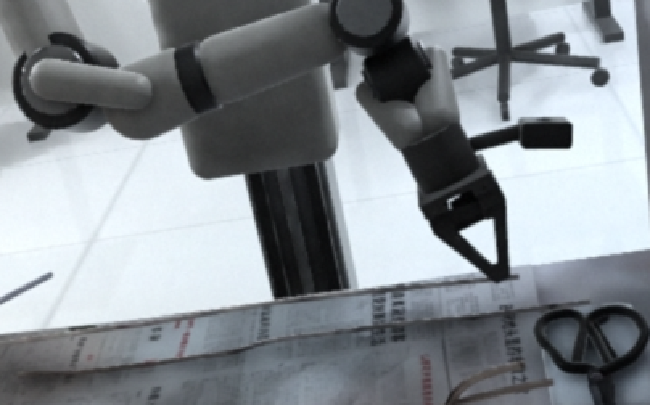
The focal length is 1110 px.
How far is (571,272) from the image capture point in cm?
104.4

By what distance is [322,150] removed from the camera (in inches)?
47.37

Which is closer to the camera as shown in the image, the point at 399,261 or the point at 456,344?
the point at 456,344

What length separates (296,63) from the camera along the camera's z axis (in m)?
0.960

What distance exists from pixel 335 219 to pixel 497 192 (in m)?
0.474

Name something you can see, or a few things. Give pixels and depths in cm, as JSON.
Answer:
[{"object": "white rounded rectangular box", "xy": [631, 391], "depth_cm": 81.4}]

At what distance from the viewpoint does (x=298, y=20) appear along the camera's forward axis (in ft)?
3.132

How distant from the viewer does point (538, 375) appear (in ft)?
2.934

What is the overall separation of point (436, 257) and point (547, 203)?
37.1 cm

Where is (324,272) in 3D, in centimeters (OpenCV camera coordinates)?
(-0.1, 8.9, 140.9)

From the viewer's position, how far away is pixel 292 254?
1.401 meters

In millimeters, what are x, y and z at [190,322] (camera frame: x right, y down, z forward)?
(-133, 119, 1089)

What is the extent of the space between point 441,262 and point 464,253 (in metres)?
1.768

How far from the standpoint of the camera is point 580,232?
2.742m

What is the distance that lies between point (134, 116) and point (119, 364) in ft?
0.787

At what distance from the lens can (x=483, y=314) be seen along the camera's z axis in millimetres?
989
